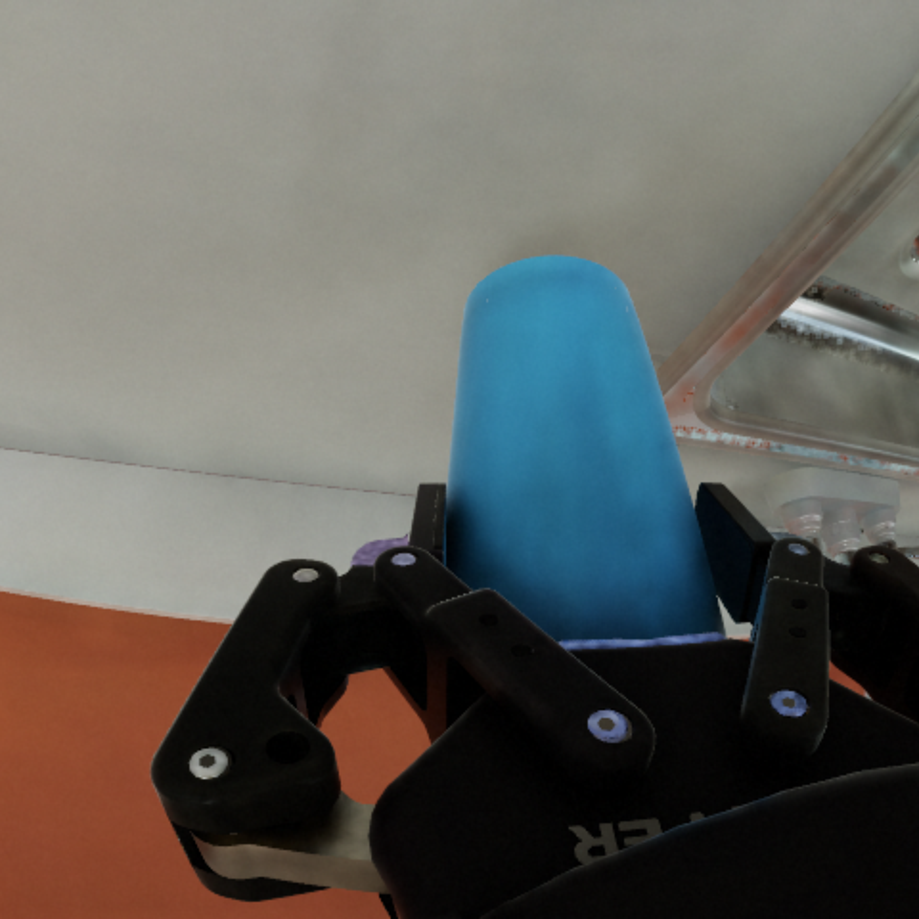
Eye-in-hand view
Prompt: Relative to the TCP, is point (x=140, y=263) off to the right?
Response: No

Prompt: Relative to the TCP, is point (x=177, y=475) off to the right?
Response: No

Prompt: Relative to the TCP, is point (x=397, y=489) off to the right?
Response: No

Prompt: How far forward is point (x=397, y=489), measured from the fingertips along where the gripper points? In mm, please.
Response: Only counting the approach direction, point (x=397, y=489) is forward of the fingertip plane by 265 mm.

